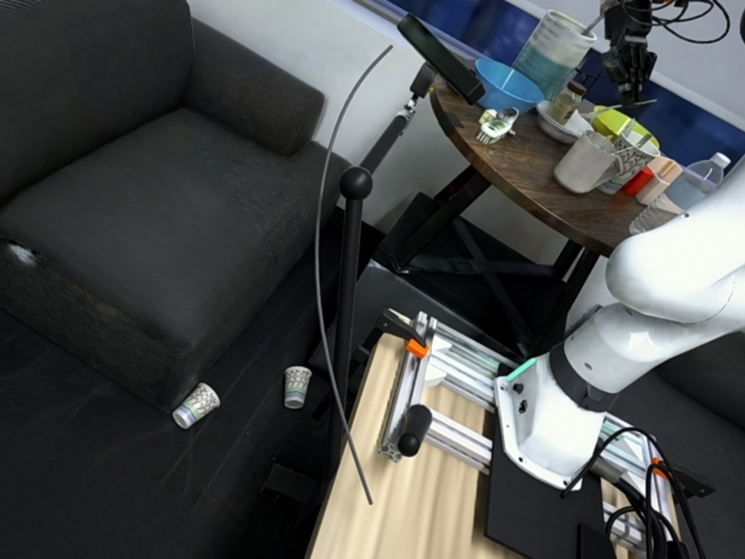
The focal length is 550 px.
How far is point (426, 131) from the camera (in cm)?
207.9
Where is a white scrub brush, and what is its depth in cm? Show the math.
Location: (490, 131)
Endpoints: (480, 140), (517, 111)
Size in pixels = sqrt((517 - 480)^2 + (140 - 111)^2) = 47 px
Actual size ≈ 10.1 cm
Depth = focal length * actual size / size in pixels = 550 * 10.1 / 47 = 118.2 cm
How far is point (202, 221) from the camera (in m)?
1.654
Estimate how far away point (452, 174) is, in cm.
213.2
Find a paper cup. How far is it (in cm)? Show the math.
Location: (297, 390)
Endpoints: (298, 366), (298, 408)
Size in pixels = 408 - 366 = 42 px
Actual size ≈ 13.2 cm
Depth = focal length * actual size / size in pixels = 550 * 13.2 / 42 = 172.9 cm
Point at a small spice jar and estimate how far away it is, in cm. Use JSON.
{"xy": [563, 109], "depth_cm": 127.2}
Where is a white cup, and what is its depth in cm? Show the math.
Location: (587, 164)
Endpoints: (571, 191), (610, 142)
Size in pixels = sqrt((610 - 571)^2 + (191 - 142)^2) = 63 px
Actual size ≈ 12.2 cm
Depth = focal length * actual size / size in pixels = 550 * 12.2 / 63 = 106.5 cm
